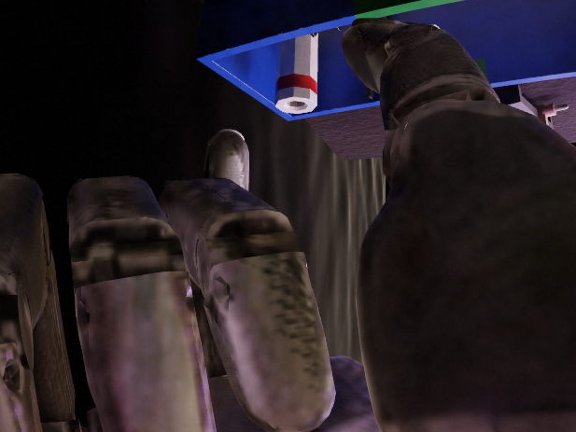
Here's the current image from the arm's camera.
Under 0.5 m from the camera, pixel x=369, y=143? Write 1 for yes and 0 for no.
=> 0
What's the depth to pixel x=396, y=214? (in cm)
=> That's 5.9 cm.
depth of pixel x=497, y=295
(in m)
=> Somewhere near 0.045 m.
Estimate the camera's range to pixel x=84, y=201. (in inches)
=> Its depth is about 2.7 in.
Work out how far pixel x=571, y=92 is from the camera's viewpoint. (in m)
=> 0.558 m, roughly.
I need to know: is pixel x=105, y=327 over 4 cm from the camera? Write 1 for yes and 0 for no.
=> 1
